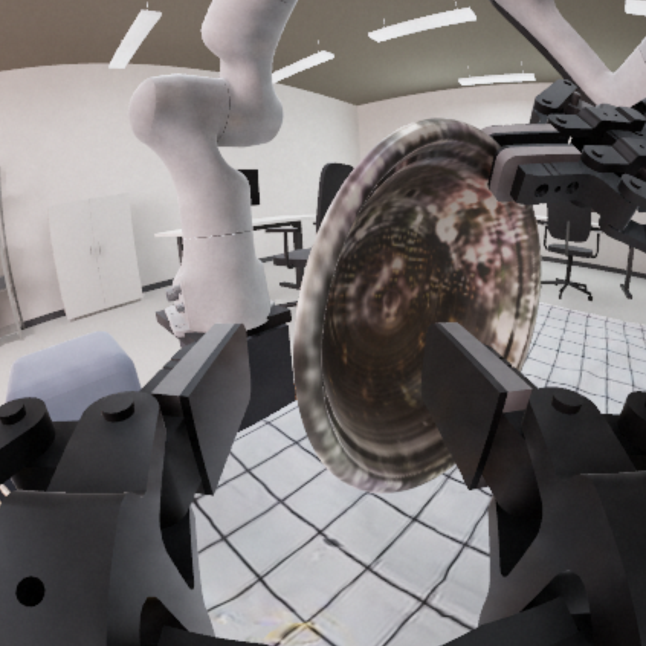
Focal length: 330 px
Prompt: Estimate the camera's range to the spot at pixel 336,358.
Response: 12.6 cm.

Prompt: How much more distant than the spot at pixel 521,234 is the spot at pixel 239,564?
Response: 2.8 cm.

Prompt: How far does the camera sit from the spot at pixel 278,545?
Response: 16.6 cm.

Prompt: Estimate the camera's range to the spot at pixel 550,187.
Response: 9.0 cm.

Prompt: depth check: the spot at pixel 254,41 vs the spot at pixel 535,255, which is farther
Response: The spot at pixel 254,41.

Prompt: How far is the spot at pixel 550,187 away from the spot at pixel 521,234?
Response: 3.7 cm.

